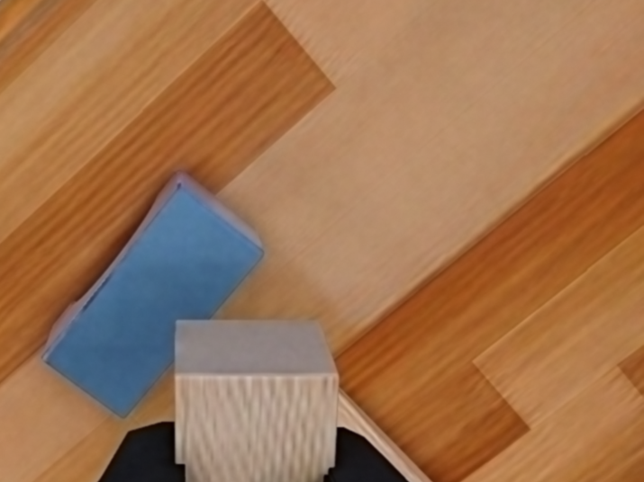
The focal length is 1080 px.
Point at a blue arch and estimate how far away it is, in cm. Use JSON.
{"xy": [113, 314], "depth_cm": 28.8}
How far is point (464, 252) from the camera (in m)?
0.314
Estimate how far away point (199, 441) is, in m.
0.191
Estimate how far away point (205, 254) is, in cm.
28.3
